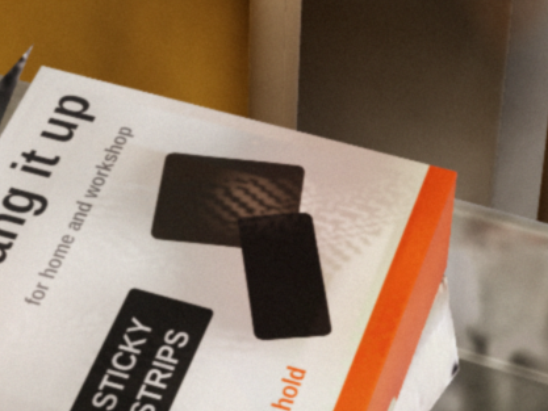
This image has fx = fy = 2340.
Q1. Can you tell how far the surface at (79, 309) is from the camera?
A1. roughly 79.1 centimeters

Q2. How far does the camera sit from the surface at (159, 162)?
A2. roughly 84.0 centimeters

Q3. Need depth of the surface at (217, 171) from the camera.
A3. roughly 83.7 centimeters

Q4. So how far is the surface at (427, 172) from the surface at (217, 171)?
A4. roughly 7.5 centimeters

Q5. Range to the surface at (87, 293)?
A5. roughly 79.6 centimeters

